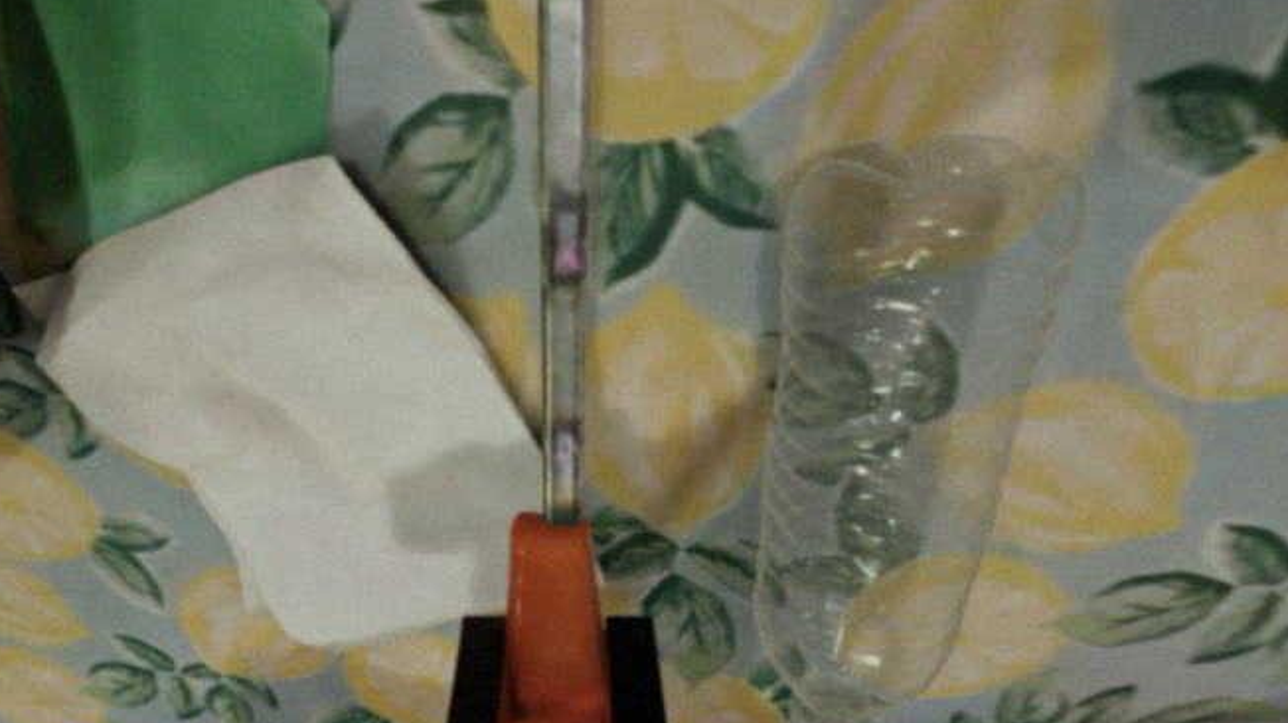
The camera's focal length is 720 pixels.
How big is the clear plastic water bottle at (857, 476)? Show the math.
Actual size ≈ 15.8 cm
Edges: (792, 690), (963, 134)
Size in the image = √((963 - 792)² + (690 - 134)²) = 582 px
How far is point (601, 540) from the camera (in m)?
0.273
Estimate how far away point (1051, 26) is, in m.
0.168
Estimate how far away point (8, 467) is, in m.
0.300
